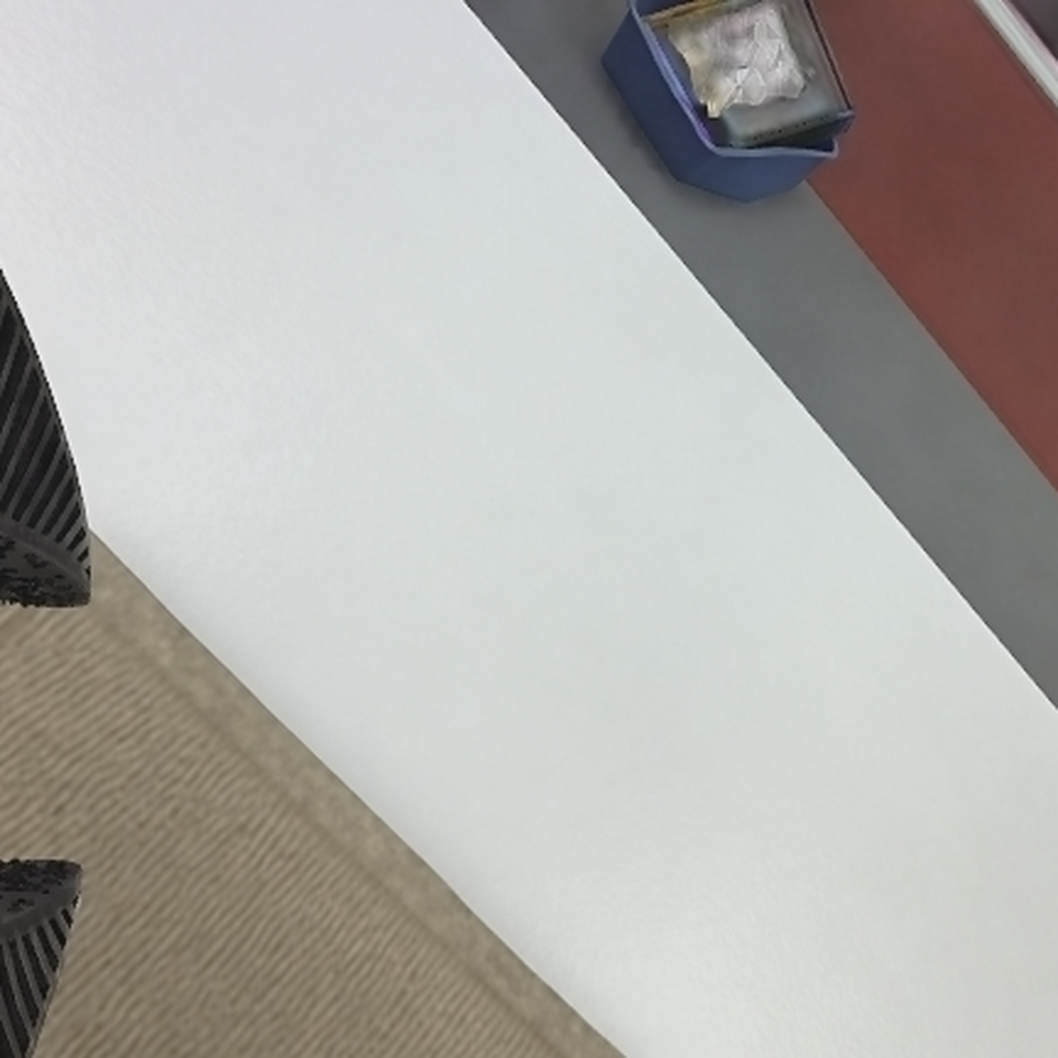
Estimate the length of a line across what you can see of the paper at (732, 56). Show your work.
Actual size ~ 12.8 cm
Opposite edges: (688, 68), (788, 43)
Apparent size = sqrt((788 - 688)**2 + (68 - 43)**2) = 103 px
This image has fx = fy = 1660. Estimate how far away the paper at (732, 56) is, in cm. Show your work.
Distance from the camera = focal length * actual size / apparent size = 1660 * 12.8 / 103 = 206.3 cm
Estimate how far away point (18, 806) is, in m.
0.279
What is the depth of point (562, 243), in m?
0.448
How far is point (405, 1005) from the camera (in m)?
0.308
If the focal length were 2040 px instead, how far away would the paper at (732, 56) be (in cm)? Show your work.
Distance from the camera = focal length * actual size / apparent size = 2040 * 12.8 / 103 = 253.5 cm
